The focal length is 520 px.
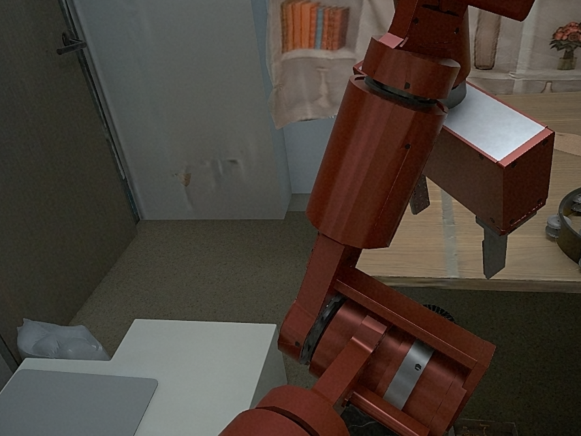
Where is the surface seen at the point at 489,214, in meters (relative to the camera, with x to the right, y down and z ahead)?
(0.141, -0.003, 0.368)

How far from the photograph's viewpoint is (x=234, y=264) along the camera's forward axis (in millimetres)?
2310

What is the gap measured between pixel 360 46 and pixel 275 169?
3.623 feet

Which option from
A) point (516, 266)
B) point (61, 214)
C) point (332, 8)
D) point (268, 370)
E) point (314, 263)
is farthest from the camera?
point (61, 214)

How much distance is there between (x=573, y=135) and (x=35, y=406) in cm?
152.0

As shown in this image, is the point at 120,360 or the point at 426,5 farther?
the point at 120,360

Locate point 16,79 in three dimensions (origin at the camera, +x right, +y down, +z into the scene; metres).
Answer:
(-0.946, -0.479, 1.808)

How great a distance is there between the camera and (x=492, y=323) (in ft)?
6.068

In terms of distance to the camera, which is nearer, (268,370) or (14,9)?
(268,370)

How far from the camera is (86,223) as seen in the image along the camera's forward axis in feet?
7.216

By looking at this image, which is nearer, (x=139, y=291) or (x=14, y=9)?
(x=14, y=9)

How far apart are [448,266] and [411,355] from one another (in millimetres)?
532

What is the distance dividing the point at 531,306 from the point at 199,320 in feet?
4.092

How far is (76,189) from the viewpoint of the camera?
2134mm

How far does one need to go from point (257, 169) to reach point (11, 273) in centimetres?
110.3

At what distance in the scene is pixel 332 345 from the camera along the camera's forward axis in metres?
0.334

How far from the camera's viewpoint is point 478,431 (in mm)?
1451

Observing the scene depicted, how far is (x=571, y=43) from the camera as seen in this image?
1265mm

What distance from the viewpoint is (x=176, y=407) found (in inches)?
54.53

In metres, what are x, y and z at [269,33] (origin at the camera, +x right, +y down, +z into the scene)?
(-0.052, -0.457, 1.285)

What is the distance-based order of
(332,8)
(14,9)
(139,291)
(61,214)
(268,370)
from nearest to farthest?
(332,8), (268,370), (14,9), (61,214), (139,291)

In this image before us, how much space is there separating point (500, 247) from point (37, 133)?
186.7 centimetres

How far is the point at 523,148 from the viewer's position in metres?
0.321
